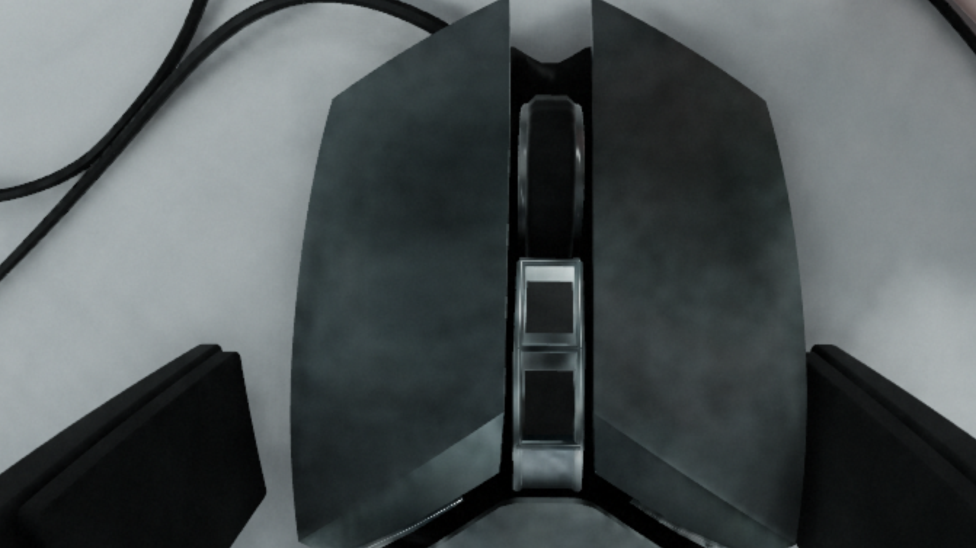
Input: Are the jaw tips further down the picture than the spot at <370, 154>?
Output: Yes.
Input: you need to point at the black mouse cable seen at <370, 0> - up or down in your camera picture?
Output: Up.
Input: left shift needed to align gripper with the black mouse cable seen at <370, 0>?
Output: Yes.
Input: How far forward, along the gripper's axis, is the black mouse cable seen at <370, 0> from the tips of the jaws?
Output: 25 mm.
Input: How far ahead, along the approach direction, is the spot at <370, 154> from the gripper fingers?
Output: 6 mm.
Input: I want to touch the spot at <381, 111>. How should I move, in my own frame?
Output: 17 mm left; 41 mm up; 9 mm forward.
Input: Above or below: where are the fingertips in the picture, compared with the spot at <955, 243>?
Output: Below.
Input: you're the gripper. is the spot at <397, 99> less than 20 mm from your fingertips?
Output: No.
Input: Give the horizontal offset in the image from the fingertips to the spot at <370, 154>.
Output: 18 mm left.
